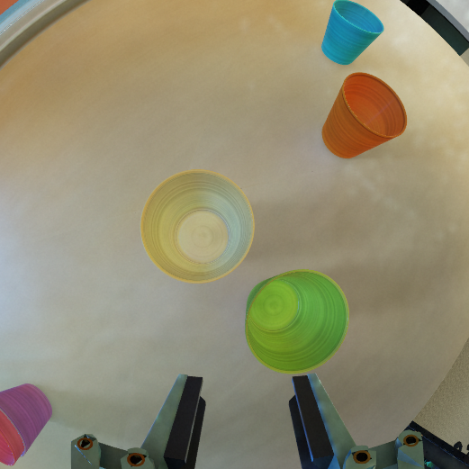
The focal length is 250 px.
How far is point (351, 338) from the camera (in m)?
0.240
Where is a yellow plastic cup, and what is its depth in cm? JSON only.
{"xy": [197, 238], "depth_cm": 24.1}
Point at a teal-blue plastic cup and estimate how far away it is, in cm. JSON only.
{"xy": [348, 39], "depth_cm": 25.2}
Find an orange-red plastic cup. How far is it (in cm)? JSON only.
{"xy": [359, 116], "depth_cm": 26.6}
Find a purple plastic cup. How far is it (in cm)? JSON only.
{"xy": [32, 401], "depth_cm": 15.5}
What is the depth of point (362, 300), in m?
0.250
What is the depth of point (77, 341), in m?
0.206
